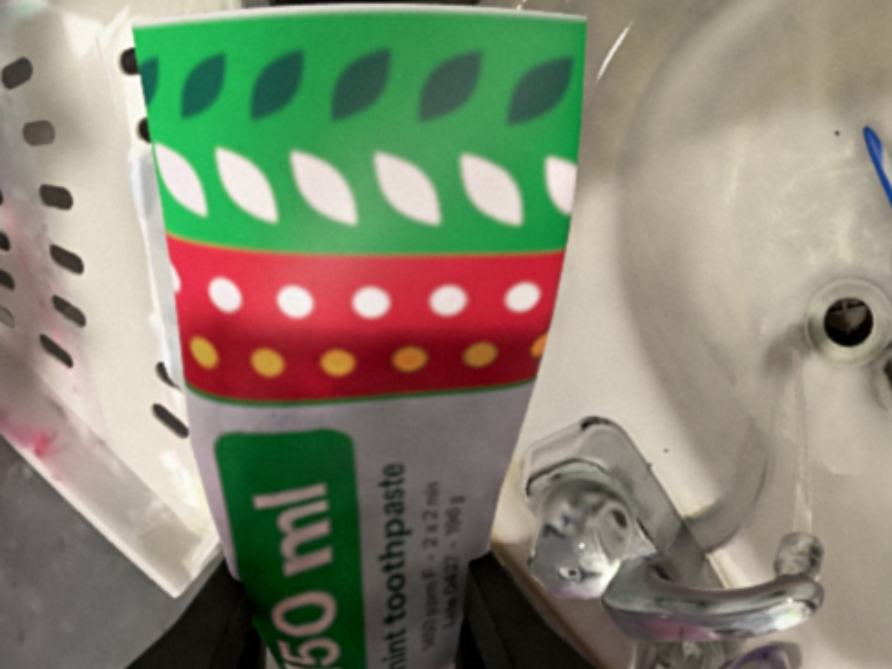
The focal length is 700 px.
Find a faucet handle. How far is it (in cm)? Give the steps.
Pixel: (567, 563)
Edge pixels: (566, 597), (595, 481)
Apparent span = sqrt((595 - 566)**2 + (597 - 481)**2) = 120 px
Actual span ~ 5.3 cm
Depth = focal length * actual span / apparent span = 700 * 5.3 / 120 = 30.9 cm
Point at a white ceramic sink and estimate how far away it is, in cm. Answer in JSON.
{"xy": [838, 331], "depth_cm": 37.3}
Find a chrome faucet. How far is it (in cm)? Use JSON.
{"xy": [677, 596], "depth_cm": 27.7}
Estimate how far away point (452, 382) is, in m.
0.081
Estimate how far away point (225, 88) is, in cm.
6.3
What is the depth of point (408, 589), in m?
0.106
